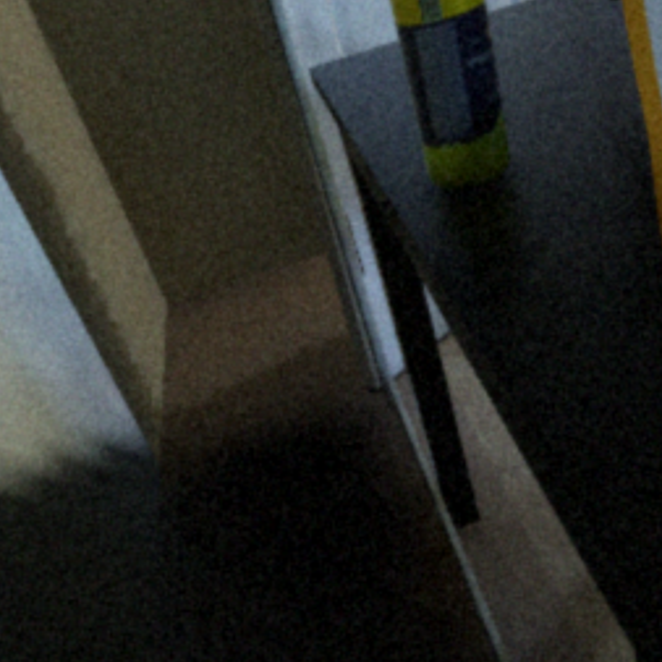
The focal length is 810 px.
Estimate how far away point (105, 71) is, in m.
2.000
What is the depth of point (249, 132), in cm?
214.8
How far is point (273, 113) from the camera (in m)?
2.134
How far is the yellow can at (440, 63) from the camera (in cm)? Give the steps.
True span ≈ 5.6 cm
Opposite edges: (405, 69), (494, 55)
Span in pixels = √((494 - 405)² + (69 - 55)²) = 90 px
Distance = focal length × true span / span in pixels = 810 × 5.6 / 90 = 50.4 cm
